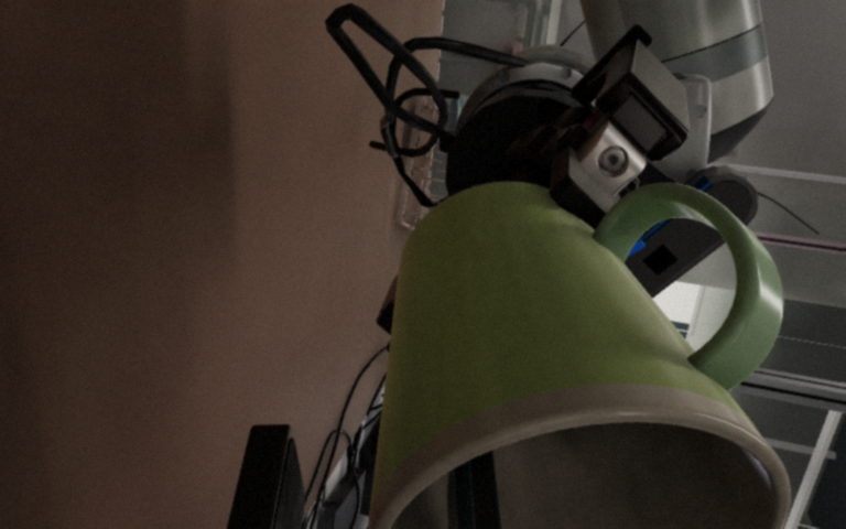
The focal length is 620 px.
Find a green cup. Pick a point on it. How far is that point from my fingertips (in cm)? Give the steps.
Where the fingertips would meet: at (372, 463), depth ≈ 11.9 cm
Green cup: at (646, 412), depth ≈ 9.1 cm
Ahead = object depth − fingertip depth = 9.1 − 11.9 = -2.8 cm
Right of the fingertips ≈ 4.2 cm
Down from the fingertips ≈ -1.6 cm
Total distance = √(ahead² + right² + down²) = √((-2.8)² + 4.2² + (-1.6)²) = 5.3 cm
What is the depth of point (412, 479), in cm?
9.8
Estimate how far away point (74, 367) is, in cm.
37.6
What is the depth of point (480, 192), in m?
0.16
